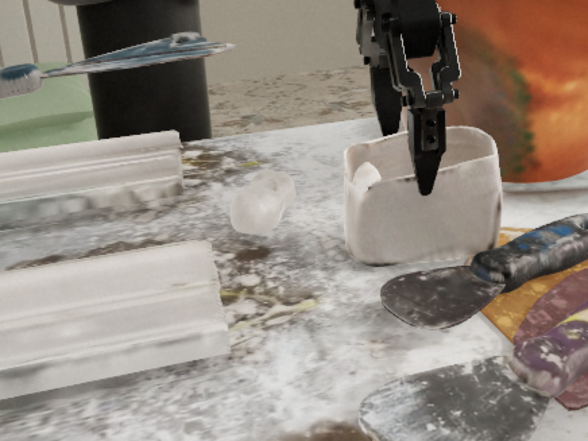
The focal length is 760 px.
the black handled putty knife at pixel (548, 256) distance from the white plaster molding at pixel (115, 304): 0.273 m
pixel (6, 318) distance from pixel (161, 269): 0.091 m
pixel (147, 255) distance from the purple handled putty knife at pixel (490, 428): 0.228 m
